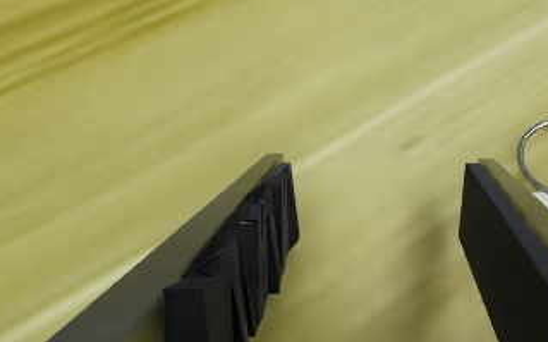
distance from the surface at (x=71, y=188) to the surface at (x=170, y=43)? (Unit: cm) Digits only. 6.1
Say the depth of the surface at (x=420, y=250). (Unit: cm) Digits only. 10.3
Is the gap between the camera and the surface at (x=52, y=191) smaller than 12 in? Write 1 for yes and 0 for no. 1
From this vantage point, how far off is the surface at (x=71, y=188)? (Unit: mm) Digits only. 142
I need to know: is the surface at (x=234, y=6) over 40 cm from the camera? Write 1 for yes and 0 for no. 0
